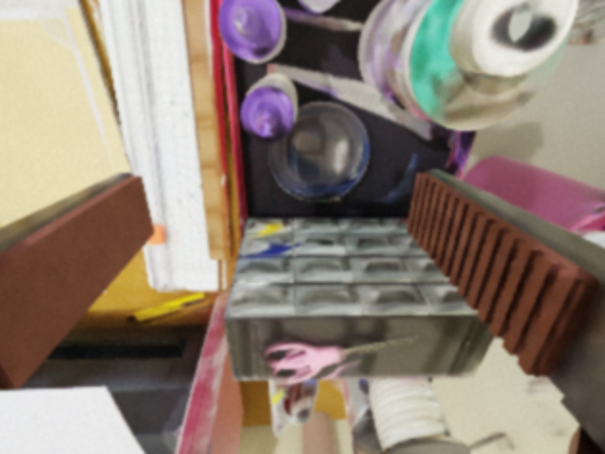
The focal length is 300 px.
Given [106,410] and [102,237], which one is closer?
[102,237]

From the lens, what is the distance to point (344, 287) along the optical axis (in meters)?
0.241

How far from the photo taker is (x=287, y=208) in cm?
34.9

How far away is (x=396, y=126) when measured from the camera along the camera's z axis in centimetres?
30.9

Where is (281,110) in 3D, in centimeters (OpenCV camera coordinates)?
(-1.3, -7.0, 18.4)

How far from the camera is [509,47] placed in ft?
0.459

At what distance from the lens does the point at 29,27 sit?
0.245 metres

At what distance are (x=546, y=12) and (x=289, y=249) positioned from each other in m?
0.221

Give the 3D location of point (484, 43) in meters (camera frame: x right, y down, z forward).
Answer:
(0.081, -0.081, 0.140)

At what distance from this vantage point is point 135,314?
415mm

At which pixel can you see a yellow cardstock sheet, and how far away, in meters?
(20, 64), 0.257 meters

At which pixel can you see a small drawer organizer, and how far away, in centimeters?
(294, 264), 27.2 centimeters

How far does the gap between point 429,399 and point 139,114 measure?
41.2 centimetres

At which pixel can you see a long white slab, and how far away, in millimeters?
(169, 122), 291 millimeters

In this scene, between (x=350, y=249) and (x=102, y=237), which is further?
(x=350, y=249)

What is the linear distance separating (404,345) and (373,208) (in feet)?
0.542

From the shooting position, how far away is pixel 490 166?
105.1 cm

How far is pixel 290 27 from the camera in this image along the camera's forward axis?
0.863ft

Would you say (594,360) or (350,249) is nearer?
(594,360)

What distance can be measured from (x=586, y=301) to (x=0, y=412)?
0.394 meters
